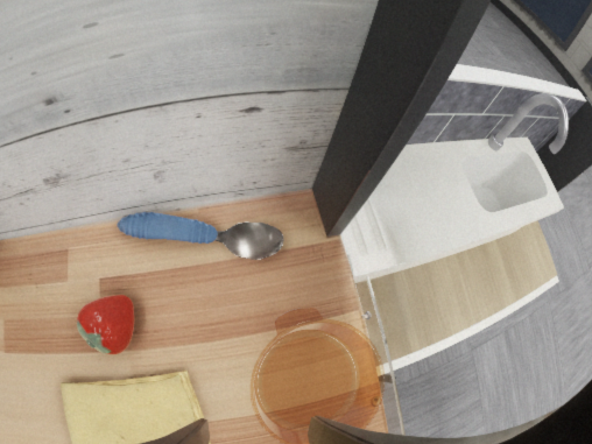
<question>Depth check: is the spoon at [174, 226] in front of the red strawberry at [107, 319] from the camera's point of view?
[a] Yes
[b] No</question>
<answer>[b]</answer>
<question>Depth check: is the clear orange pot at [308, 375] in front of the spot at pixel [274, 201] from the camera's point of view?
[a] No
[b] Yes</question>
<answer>[b]</answer>
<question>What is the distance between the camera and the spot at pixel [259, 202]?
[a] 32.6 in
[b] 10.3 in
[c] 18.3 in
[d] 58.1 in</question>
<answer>[b]</answer>
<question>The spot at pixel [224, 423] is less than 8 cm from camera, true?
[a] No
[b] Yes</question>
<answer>[a]</answer>
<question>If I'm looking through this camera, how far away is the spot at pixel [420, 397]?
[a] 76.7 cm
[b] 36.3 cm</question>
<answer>[a]</answer>
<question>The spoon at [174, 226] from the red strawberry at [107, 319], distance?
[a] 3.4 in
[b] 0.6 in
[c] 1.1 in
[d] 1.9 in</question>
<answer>[a]</answer>
